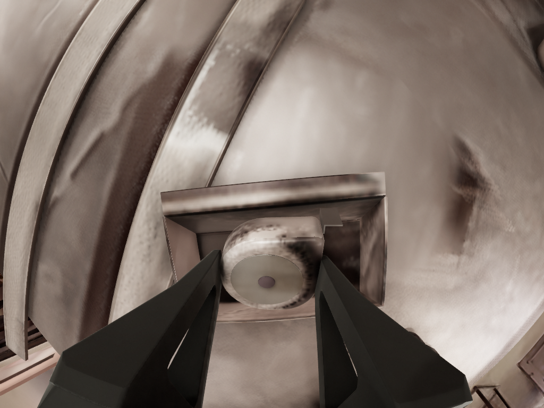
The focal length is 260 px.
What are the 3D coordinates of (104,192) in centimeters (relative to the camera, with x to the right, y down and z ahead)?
(-10.9, -0.7, 14.8)

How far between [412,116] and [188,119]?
0.130m

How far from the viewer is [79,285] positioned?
159 mm

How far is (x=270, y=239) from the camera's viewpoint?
9.6 centimetres

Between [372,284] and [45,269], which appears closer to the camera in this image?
[372,284]

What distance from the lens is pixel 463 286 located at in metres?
0.153

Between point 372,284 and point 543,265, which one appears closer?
point 372,284

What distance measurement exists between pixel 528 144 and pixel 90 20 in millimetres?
341

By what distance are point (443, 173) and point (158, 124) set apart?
17.8 centimetres

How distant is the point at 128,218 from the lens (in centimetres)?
15.0

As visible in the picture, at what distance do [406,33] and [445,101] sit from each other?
0.167 feet

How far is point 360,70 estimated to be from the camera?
0.442 ft

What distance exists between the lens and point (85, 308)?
0.533 ft

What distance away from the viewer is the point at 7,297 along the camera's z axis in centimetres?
15.5

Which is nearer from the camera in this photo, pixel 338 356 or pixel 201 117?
pixel 338 356

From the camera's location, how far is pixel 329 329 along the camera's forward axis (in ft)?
0.296

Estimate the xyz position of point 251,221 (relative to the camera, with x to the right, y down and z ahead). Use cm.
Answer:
(-0.8, 0.7, 10.7)
